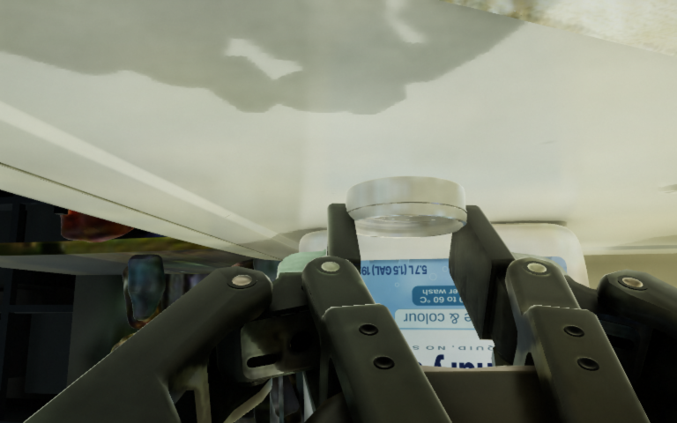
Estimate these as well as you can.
[INFO] farthest of the small white screw cap at (376, 201) and pixel (234, 160): pixel (234, 160)
[INFO] measured distance pixel (457, 25) to the small white screw cap at (376, 201): 4.7 cm
[INFO] lens-to-pixel (284, 62) distance: 16.1 cm
[INFO] closer one (pixel (439, 204), pixel (253, 261)): pixel (439, 204)
[INFO] pixel (543, 240) ↔ pixel (297, 29) distance: 30.3 cm
[INFO] closest to lens, pixel (297, 29) or pixel (543, 240): pixel (297, 29)
[INFO] estimated depth of pixel (457, 25): 14.1 cm
[INFO] distance between pixel (284, 62) and pixel (439, 204): 5.8 cm
